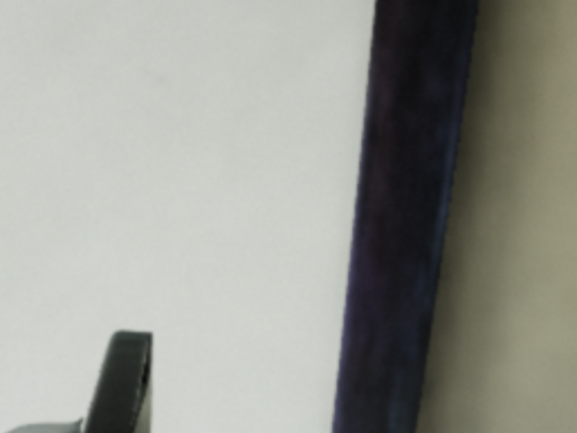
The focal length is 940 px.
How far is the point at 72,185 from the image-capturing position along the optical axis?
8.32 inches

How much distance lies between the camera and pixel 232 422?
22.4 centimetres

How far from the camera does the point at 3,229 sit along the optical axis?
0.217 metres

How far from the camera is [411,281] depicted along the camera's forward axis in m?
0.205

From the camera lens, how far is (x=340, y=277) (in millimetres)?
209

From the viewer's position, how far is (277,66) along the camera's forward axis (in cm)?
19.7

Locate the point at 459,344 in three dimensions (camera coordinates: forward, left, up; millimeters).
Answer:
(225, -40, -31)

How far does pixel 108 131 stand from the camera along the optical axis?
206 mm

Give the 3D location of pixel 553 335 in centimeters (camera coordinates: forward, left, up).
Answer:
(22.1, -6.1, -2.8)

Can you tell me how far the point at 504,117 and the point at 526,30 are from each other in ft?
0.059

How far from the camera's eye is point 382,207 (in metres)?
0.201

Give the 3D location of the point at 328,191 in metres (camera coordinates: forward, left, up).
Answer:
(0.204, -0.008, 0.005)

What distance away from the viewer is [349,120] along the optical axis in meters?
0.199
